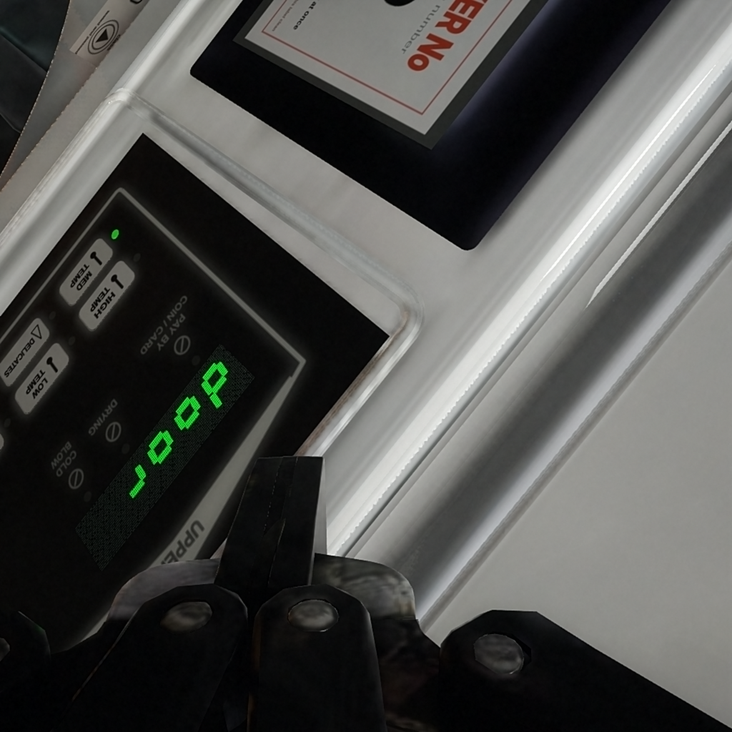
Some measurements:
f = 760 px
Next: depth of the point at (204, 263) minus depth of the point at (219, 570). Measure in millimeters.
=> 137
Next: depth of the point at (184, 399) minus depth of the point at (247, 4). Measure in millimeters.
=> -45
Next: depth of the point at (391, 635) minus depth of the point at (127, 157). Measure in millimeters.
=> -179
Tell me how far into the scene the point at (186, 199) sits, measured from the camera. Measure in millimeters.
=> 239
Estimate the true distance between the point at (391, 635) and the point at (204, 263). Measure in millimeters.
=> 165
